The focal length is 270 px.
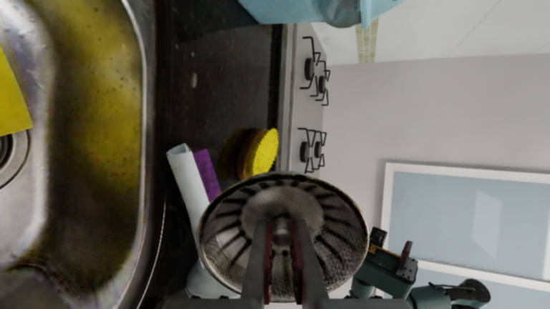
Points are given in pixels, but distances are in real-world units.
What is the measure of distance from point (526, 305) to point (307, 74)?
4.812ft

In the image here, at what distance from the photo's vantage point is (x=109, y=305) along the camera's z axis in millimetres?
261

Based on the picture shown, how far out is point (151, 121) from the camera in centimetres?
29.0

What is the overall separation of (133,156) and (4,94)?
0.429 ft

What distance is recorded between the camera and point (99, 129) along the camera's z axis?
0.977 feet

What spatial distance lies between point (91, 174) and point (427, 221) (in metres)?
1.46

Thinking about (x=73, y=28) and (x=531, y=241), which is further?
(x=531, y=241)

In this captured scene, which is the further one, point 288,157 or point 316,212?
point 288,157

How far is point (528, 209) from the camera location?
1209 mm

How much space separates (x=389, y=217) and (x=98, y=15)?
1435 millimetres

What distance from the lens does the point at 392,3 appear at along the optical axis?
0.42 m

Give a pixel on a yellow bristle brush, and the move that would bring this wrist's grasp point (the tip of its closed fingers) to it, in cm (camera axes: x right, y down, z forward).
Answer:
(256,149), offset (-3.3, -5.1, 30.0)

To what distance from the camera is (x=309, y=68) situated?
0.83 meters

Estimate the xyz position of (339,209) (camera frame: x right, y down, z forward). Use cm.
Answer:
(3.3, 2.8, 13.6)

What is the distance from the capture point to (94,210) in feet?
1.01

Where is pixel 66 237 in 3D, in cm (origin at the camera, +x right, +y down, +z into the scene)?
(-24.5, 9.8, 31.5)

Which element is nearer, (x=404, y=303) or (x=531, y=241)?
(x=404, y=303)

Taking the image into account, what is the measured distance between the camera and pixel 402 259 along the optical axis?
0.42 metres
